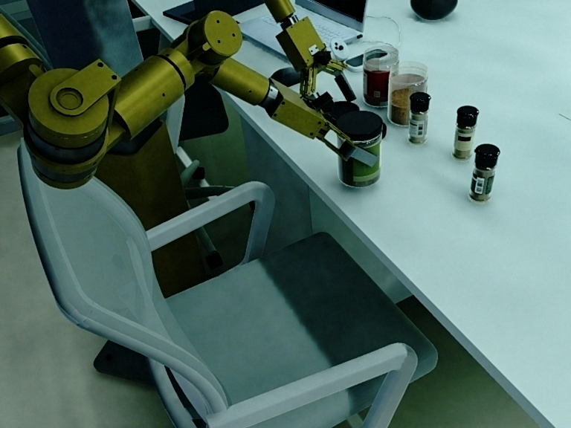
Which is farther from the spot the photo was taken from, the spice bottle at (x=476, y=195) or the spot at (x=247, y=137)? the spot at (x=247, y=137)
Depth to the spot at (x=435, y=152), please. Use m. 1.12 m
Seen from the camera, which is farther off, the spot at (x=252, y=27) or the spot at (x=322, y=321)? the spot at (x=252, y=27)
